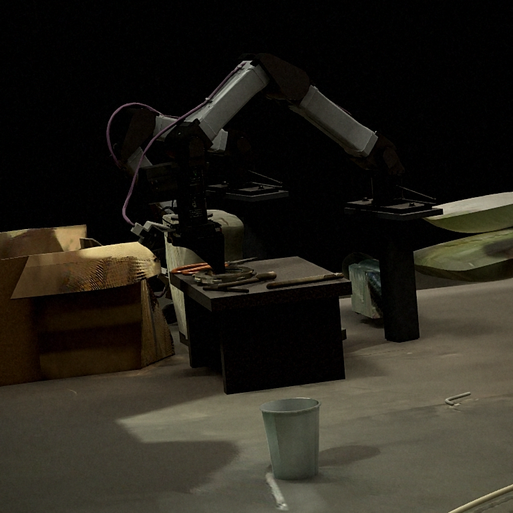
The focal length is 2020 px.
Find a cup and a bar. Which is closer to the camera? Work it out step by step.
Cup: pixel (292, 457), depth ≈ 307.2 cm
Bar: pixel (288, 283), depth ≈ 375.8 cm
Comparison: 307.2 < 375.8
Answer: cup
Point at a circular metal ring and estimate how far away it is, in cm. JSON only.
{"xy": [204, 274], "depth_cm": 388.5}
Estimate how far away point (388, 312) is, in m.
4.170
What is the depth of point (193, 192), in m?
3.881
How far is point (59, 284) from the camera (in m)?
4.015
